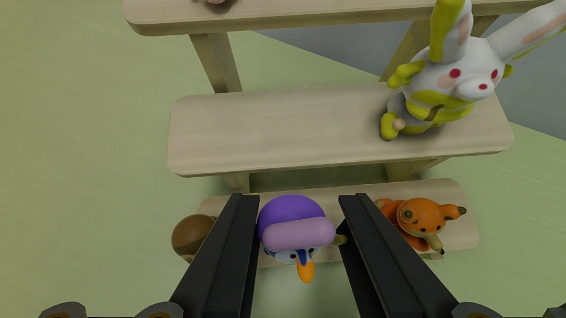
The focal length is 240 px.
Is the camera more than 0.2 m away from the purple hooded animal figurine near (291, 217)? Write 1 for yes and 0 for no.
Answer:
0
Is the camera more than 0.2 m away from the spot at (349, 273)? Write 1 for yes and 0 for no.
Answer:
0
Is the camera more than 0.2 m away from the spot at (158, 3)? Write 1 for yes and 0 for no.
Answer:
0
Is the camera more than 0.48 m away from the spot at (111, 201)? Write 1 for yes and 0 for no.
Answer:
0
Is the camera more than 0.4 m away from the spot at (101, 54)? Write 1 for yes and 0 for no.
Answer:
0
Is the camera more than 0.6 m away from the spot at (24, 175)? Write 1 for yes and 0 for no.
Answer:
0
